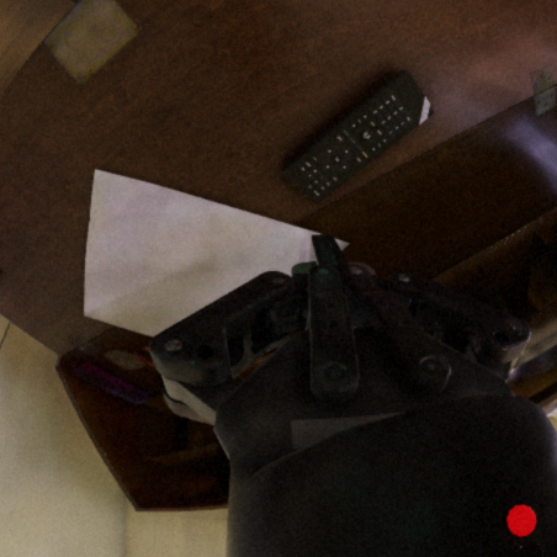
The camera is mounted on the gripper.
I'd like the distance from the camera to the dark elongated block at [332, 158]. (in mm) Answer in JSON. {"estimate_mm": 311}
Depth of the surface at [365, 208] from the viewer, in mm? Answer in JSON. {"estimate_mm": 383}
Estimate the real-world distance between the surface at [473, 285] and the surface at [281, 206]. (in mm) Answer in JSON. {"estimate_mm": 378}
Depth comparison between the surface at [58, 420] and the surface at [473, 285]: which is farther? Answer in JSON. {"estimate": "surface at [58, 420]"}
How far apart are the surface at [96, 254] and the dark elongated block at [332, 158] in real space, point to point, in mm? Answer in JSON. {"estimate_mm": 305}
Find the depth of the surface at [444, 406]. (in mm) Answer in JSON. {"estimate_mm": 43}
